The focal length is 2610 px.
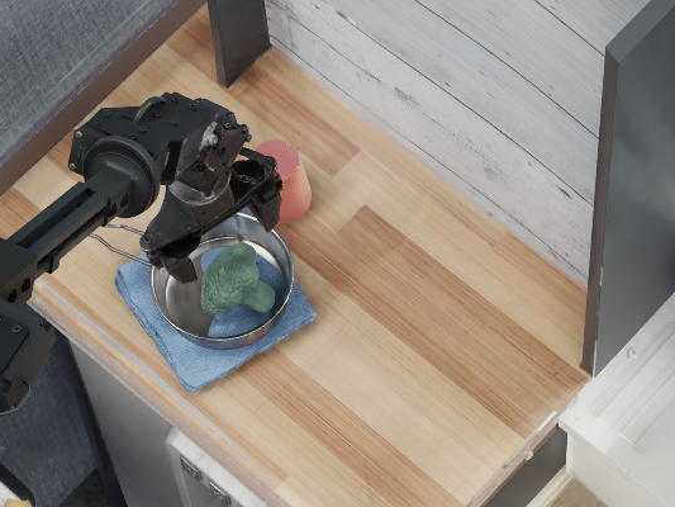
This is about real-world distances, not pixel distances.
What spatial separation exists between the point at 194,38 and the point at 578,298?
0.340 m

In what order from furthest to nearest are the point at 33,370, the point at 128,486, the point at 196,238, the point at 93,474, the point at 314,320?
the point at 93,474, the point at 128,486, the point at 314,320, the point at 196,238, the point at 33,370

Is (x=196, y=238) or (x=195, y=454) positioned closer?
(x=196, y=238)

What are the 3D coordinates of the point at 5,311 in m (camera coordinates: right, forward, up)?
(-0.170, 1.335, -0.030)

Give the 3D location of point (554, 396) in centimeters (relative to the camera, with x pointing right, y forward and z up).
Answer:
(14.4, 172.8, -9.4)

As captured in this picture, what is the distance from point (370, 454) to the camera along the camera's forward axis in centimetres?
171.7

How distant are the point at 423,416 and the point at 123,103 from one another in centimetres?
32.2

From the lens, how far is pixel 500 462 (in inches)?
67.30

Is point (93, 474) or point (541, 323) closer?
point (541, 323)

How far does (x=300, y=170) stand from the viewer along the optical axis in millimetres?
1763

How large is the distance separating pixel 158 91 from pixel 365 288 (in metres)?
0.215

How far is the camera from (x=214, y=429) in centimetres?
173.1

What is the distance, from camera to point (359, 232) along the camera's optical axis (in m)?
1.790

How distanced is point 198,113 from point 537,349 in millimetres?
331

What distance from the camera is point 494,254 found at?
5.830ft

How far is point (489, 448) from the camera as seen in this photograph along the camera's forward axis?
5.624 feet

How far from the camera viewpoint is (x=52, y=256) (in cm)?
141.4
